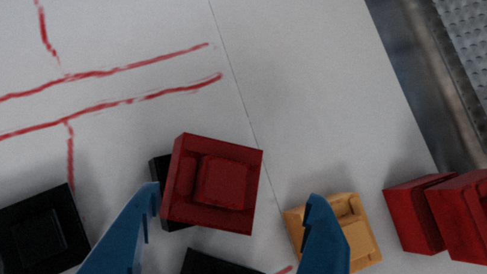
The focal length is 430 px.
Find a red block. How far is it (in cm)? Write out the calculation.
Position in the image: (194, 191)
Edge pixels: (167, 174), (256, 192)
Span in pixels = sqrt((256 - 167)**2 + (192 - 174)**2) = 91 px
Real span ~ 3.5 cm
Depth = focal length * real span / span in pixels = 430 * 3.5 / 91 = 16.5 cm
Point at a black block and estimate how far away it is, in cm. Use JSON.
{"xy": [25, 237], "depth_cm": 15.8}
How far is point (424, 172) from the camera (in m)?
0.23
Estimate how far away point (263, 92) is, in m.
0.23
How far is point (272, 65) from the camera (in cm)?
23.2
